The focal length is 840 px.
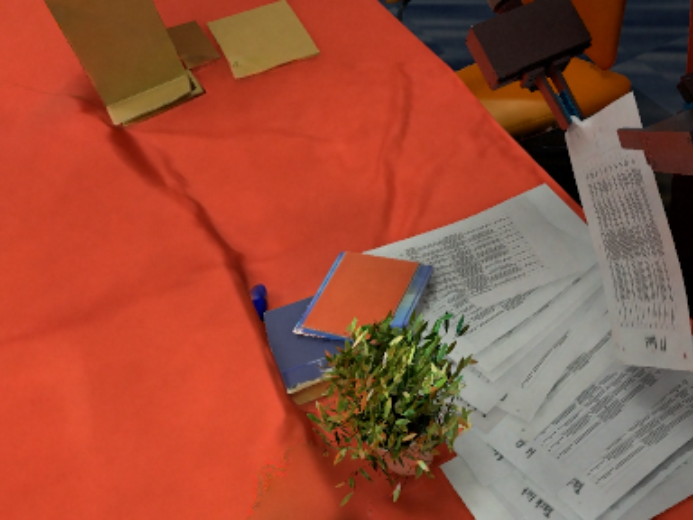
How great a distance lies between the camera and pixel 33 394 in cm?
146.4

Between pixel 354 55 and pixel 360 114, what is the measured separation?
25.8 cm

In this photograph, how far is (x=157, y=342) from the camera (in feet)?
4.751

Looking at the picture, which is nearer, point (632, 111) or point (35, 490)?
point (632, 111)

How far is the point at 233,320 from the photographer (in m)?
1.410

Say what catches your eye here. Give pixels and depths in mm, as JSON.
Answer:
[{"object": "white sheet", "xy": [545, 206], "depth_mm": 1516}, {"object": "brown box", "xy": [125, 35], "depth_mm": 2022}, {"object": "green plant", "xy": [406, 437], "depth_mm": 1049}]

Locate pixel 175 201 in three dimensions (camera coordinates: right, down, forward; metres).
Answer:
(-0.353, -0.122, 1.728)

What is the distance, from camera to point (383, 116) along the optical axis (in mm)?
1837

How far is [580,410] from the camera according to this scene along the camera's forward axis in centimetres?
121.2

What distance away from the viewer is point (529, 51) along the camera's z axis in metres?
1.135

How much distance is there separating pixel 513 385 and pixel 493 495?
7.12 inches

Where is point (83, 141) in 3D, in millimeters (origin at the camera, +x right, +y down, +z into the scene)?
(-627, -282, 1985)

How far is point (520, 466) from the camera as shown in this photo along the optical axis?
1.165m

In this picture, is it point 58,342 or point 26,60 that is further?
point 26,60

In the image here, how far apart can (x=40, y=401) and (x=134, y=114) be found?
85.2 cm

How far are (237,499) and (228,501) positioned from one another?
1.5cm

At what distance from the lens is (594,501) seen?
1.103 metres

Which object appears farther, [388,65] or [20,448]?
[388,65]
